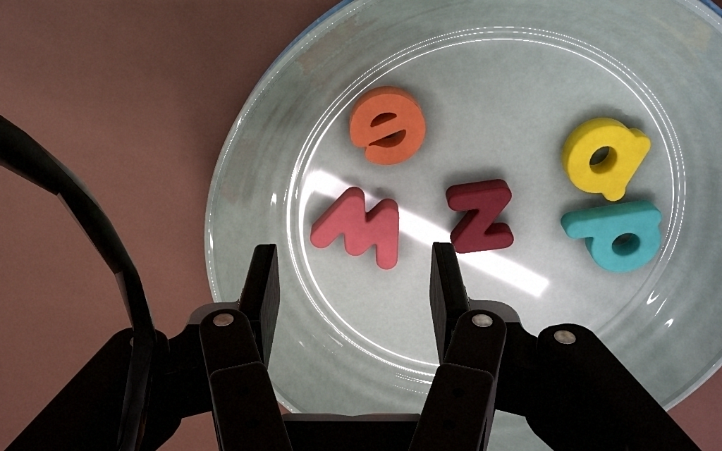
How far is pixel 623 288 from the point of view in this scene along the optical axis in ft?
0.85

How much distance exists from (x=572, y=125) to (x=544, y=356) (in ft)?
0.35

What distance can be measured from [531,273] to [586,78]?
7.8 centimetres

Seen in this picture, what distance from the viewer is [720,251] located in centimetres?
23.8

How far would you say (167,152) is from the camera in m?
0.25

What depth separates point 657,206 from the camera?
0.793 feet

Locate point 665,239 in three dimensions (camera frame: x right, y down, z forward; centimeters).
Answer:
(11.6, 0.5, 24.8)

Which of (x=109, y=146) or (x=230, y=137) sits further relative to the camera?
(x=109, y=146)

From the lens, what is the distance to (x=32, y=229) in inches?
10.32

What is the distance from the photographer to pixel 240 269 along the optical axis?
9.17 inches

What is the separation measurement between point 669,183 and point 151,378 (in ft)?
0.63

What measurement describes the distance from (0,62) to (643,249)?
24.1cm

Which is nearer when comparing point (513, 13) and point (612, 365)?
point (612, 365)

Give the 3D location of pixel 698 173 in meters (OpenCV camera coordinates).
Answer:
(0.120, -0.018, 0.231)

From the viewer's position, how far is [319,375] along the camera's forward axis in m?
0.26

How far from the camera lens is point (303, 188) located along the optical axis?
0.24m

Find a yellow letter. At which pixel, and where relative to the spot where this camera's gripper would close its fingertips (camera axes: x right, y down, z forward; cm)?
[605, 177], offset (8.7, -2.8, 2.2)

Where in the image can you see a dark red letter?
(490,236)

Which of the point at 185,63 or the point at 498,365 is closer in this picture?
the point at 498,365
